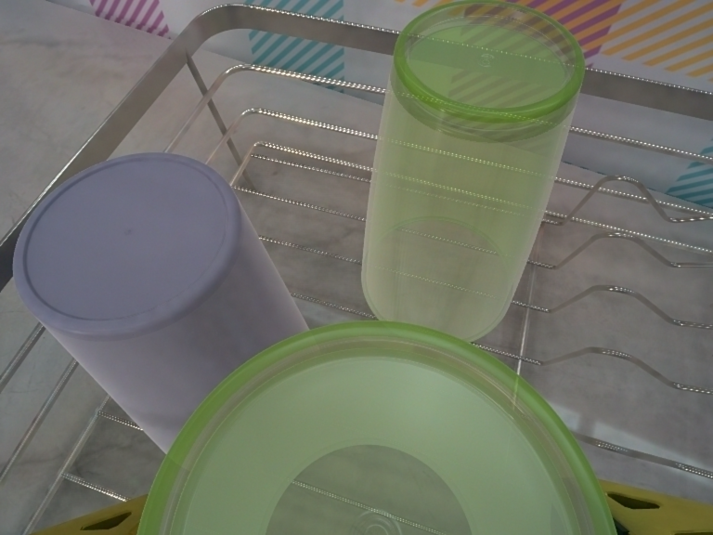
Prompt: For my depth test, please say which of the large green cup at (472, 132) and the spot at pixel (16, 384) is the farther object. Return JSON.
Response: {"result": "spot at pixel (16, 384)"}

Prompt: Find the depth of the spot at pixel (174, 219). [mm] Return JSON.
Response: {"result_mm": 134}

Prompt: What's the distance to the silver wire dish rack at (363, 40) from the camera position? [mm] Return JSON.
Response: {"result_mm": 258}

